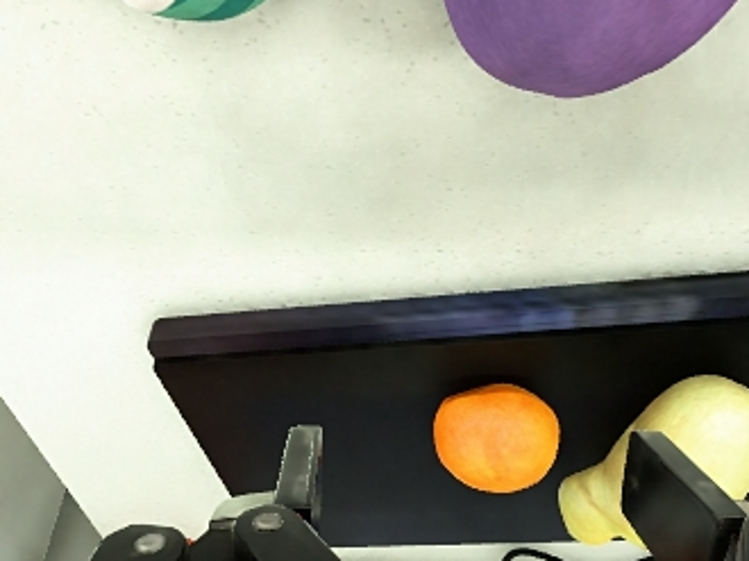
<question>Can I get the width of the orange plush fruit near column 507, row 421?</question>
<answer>5.3 centimeters</answer>
